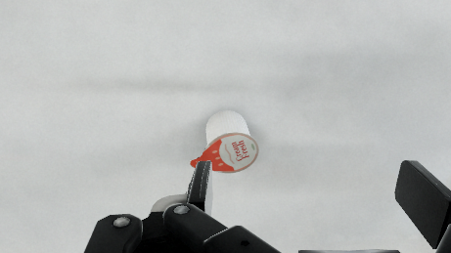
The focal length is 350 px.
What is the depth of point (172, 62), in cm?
20.4
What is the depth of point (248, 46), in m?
0.206
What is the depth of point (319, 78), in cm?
23.1
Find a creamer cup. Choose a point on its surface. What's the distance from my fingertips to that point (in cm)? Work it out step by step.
Where the fingertips would meet: at (302, 168), depth ≈ 17.3 cm
Creamer cup: at (235, 149), depth ≈ 22.1 cm
Forward = object depth − fingertip depth = 22.1 − 17.3 = 4.8 cm
Right of the fingertips ≈ -3.5 cm
Down from the fingertips ≈ -1.1 cm
Straight-line distance = √(forward² + right² + down²) = √(4.8² + (-3.5)² + (-1.1)²) = 6.0 cm
